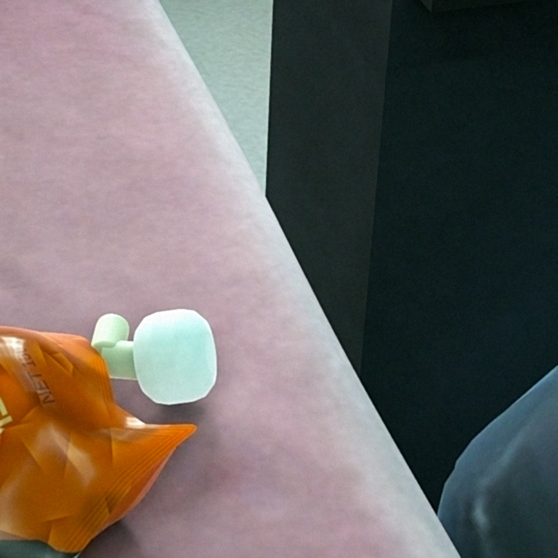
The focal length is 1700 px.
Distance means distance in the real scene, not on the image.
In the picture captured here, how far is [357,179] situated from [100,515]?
0.35m

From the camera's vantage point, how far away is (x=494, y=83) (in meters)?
0.69

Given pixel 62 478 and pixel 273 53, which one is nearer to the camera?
pixel 62 478

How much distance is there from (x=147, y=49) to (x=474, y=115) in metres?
0.16

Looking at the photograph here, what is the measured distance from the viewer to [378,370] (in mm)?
769

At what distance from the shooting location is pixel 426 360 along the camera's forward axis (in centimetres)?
77.5

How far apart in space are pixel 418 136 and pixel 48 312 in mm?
254

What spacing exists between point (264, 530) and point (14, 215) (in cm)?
15.4

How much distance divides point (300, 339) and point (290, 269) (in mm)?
34

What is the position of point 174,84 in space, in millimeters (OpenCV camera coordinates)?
(-37, -68, 591)

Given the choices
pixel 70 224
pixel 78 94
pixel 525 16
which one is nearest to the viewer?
pixel 70 224

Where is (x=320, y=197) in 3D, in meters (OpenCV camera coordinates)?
(0.019, -0.038, 0.782)

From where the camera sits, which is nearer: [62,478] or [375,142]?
[62,478]

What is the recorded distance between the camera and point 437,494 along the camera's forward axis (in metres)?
0.83

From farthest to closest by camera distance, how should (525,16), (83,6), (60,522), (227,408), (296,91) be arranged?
1. (296,91)
2. (525,16)
3. (83,6)
4. (227,408)
5. (60,522)

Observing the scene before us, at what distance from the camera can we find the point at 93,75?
1.949 ft

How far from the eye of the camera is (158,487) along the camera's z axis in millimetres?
430

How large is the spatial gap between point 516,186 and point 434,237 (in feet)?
0.14

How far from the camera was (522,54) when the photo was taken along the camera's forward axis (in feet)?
2.27

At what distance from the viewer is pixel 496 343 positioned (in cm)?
78.3

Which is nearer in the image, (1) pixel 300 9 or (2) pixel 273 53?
(1) pixel 300 9

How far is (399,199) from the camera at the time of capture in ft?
2.34

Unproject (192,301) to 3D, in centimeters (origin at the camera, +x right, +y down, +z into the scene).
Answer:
(-2.5, 0.6, 49.3)
